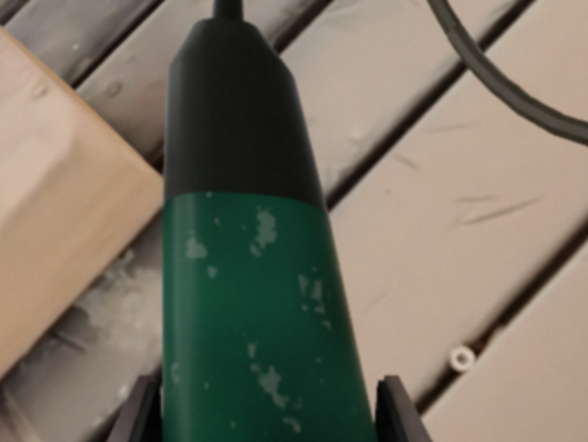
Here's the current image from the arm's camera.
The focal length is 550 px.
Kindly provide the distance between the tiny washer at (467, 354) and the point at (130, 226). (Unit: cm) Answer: They're about 14.3 cm apart.
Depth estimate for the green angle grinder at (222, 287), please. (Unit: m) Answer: Looks like 0.142 m.
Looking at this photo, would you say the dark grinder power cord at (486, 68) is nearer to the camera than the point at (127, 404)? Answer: no
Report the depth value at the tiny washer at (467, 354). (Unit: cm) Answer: The tiny washer at (467, 354) sits about 19.4 cm away.
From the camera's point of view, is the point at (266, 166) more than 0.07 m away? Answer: yes
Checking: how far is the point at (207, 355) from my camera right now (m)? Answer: I'd say 0.134 m.
